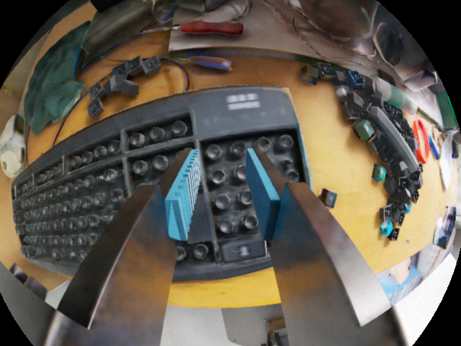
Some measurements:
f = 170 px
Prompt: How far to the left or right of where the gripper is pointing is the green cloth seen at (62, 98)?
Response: 0.21 meters to the left

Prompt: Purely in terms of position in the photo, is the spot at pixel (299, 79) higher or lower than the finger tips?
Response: Higher

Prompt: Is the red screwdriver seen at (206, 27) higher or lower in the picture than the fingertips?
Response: Higher

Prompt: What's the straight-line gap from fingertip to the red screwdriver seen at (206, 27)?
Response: Approximately 0.14 meters

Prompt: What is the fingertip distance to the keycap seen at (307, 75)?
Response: Approximately 0.13 meters

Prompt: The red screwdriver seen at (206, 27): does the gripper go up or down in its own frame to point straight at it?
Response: Up

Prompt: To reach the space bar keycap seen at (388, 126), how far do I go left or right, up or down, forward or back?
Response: 0.17 meters to the right / 0.04 meters up / 0.04 meters forward

